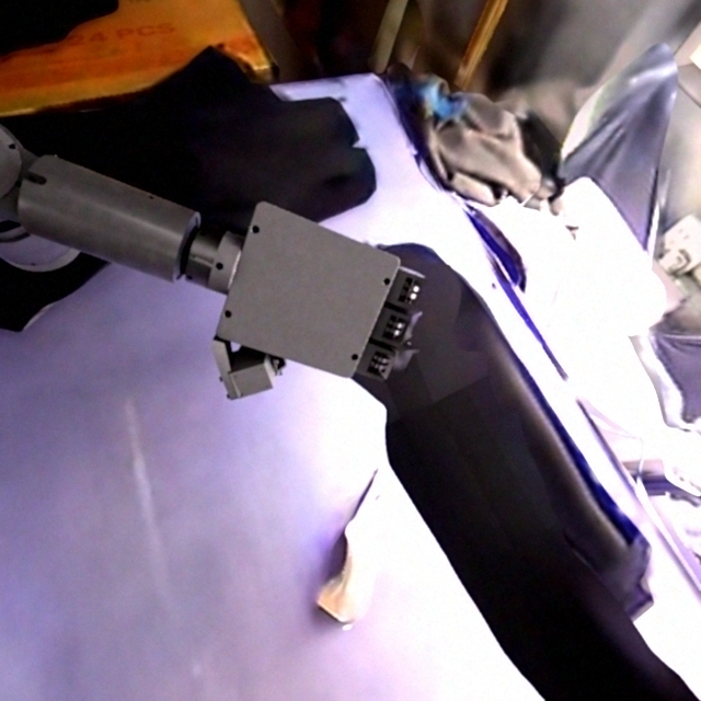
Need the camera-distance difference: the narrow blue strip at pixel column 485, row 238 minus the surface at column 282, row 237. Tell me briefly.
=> The narrow blue strip at pixel column 485, row 238 is 0.435 m farther back.
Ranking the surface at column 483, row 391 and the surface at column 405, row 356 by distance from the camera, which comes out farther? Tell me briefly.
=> The surface at column 483, row 391 is further.
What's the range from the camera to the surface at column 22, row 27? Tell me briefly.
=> It's about 0.745 m away.
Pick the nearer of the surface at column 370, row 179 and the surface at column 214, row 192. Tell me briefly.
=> Going with the surface at column 214, row 192.
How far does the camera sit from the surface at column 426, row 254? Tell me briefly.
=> Maybe 0.683 m.
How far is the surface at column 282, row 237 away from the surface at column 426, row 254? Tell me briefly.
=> It's about 0.460 m.
